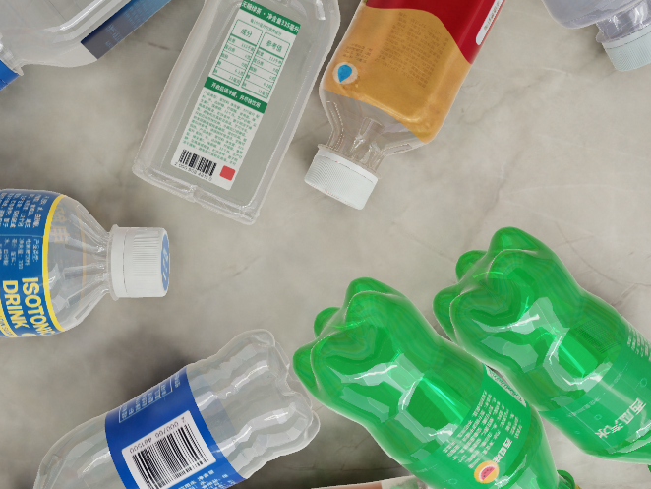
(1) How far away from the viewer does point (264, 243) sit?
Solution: 348 millimetres
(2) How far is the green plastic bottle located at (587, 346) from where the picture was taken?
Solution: 306 millimetres
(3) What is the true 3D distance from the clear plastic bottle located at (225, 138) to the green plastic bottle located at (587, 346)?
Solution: 180 millimetres
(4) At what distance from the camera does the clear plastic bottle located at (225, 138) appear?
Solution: 286 millimetres
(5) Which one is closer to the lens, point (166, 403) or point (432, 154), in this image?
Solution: point (166, 403)
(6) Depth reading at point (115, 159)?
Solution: 339 millimetres
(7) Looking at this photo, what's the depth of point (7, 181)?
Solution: 334 millimetres
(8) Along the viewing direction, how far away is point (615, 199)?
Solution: 367 millimetres
